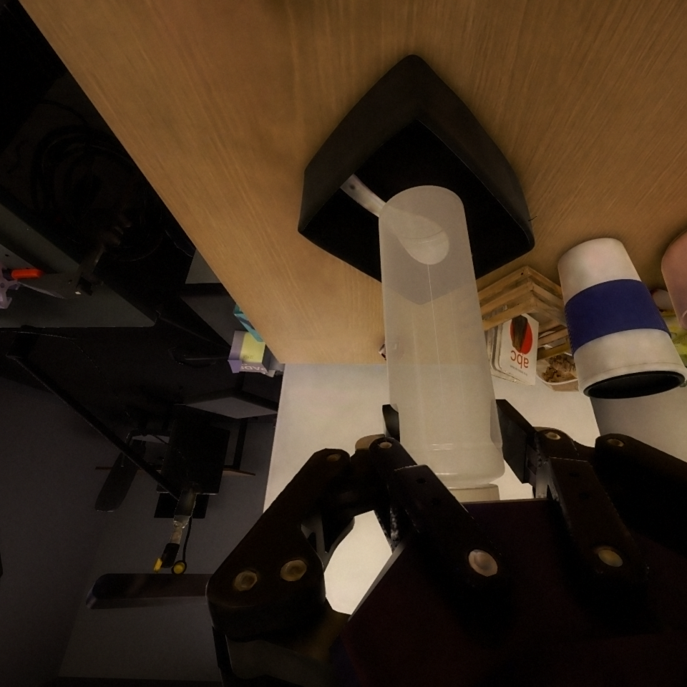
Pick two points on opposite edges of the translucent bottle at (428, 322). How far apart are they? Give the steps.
True size ≈ 14.7 cm
Edge pixels: (407, 188), (456, 488)
Apparent size = √((456 − 407)² + (488 − 188)²) = 304 px
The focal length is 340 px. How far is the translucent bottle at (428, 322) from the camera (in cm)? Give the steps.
Depth = focal length × true size ÷ apparent size = 340 × 14.7 ÷ 304 = 16.4 cm
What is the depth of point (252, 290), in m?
0.47
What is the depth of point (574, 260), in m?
0.38
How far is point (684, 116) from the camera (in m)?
0.26
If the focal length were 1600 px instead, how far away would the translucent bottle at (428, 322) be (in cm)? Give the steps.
Depth = focal length × true size ÷ apparent size = 1600 × 14.7 ÷ 304 = 77.4 cm
